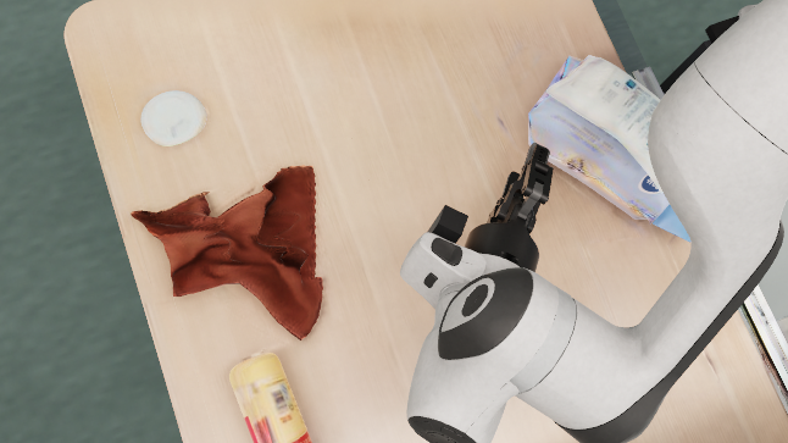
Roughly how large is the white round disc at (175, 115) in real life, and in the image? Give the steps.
Real span ≈ 8.0 cm
Edge pixels: (144, 131), (201, 103)
Span in pixels = sqrt((201 - 144)^2 + (131 - 103)^2) = 64 px
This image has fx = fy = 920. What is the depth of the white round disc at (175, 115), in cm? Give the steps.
Distance = focal length * real span / span in pixels = 920 * 8.0 / 64 = 115.0 cm
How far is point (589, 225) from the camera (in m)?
1.18
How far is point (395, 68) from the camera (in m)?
1.22
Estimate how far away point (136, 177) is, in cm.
115.2
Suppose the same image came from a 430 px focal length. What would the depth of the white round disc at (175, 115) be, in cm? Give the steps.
Distance = focal length * real span / span in pixels = 430 * 8.0 / 64 = 53.8 cm
